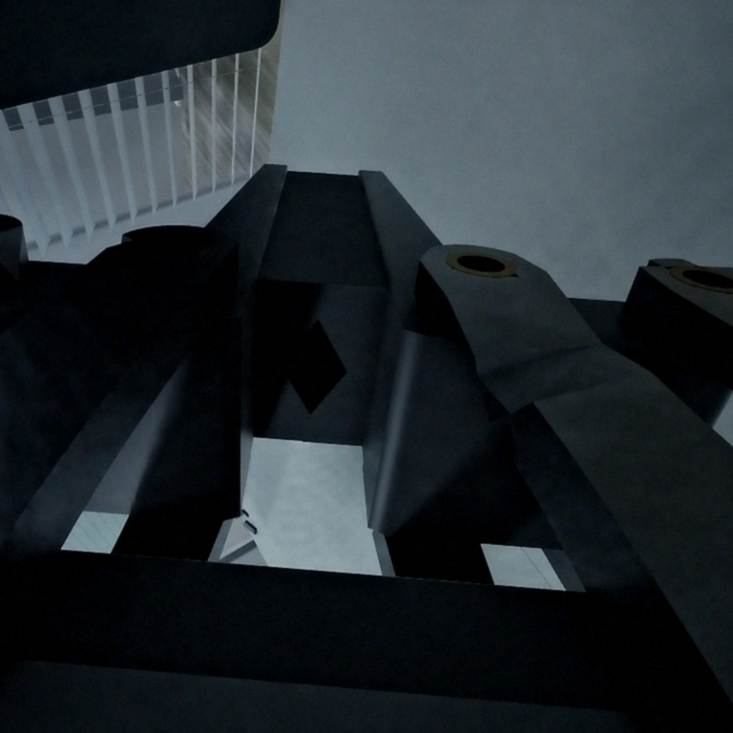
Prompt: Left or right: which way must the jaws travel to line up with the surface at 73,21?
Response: left

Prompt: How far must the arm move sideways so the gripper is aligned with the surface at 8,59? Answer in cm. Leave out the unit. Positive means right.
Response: -19.0

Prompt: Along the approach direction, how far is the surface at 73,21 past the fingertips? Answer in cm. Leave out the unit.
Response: 27.6

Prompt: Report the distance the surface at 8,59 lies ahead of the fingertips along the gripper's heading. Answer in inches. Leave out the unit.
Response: 10.2

